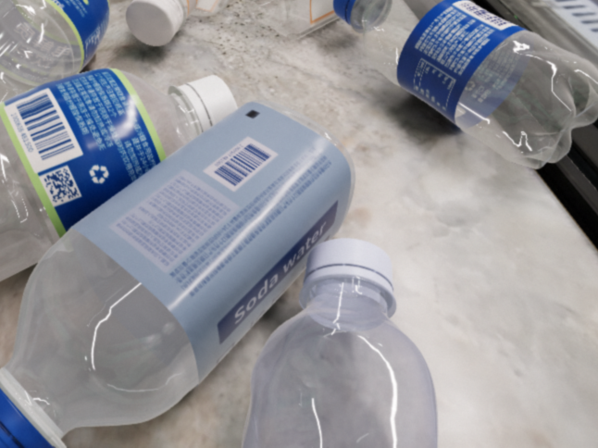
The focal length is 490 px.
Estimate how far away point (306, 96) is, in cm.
28.8
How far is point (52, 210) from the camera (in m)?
0.17
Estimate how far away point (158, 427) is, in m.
0.16
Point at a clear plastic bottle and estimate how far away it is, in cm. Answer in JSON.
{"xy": [279, 170], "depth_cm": 16.7}
